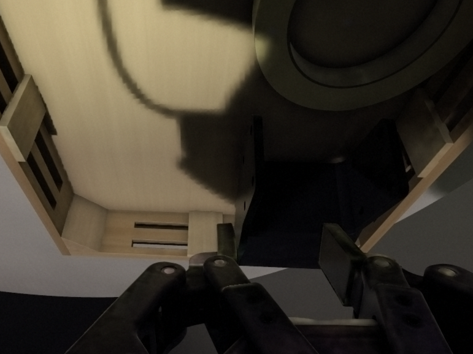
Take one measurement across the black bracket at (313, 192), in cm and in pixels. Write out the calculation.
Physical size ≈ 10.9 cm
Endpoints: (237, 190), (407, 195)
Size in pixels = √((407 - 237)² + (195 - 190)²) = 170 px
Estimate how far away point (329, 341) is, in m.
0.089
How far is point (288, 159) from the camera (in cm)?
28.6
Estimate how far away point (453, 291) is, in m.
0.108
